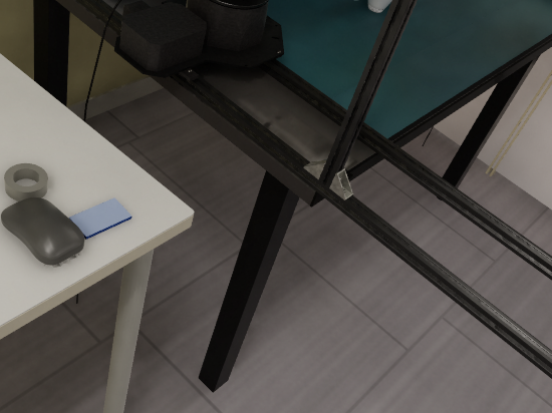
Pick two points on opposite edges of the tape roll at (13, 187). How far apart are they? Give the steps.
Physical size ≈ 5.2 cm
Edge pixels: (4, 182), (47, 182)
Size in pixels = 47 - 4 = 43 px
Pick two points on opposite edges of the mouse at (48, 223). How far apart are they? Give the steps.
Physical size ≈ 5.8 cm
Edge pixels: (26, 246), (61, 211)
Size in pixels = sqrt((61 - 26)^2 + (246 - 211)^2) = 49 px
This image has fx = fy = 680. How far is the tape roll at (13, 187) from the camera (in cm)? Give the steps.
Distance = focal length * physical size / size in pixels = 680 * 5.2 / 43 = 82.2 cm
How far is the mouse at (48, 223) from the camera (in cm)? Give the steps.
Distance = focal length * physical size / size in pixels = 680 * 5.8 / 49 = 80.5 cm
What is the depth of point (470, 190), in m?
2.256
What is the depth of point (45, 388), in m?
1.450
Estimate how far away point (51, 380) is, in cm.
146.5
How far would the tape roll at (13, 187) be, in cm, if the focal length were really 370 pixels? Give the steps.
Distance = focal length * physical size / size in pixels = 370 * 5.2 / 43 = 44.7 cm
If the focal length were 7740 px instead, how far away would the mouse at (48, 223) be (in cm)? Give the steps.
Distance = focal length * physical size / size in pixels = 7740 * 5.8 / 49 = 916.2 cm
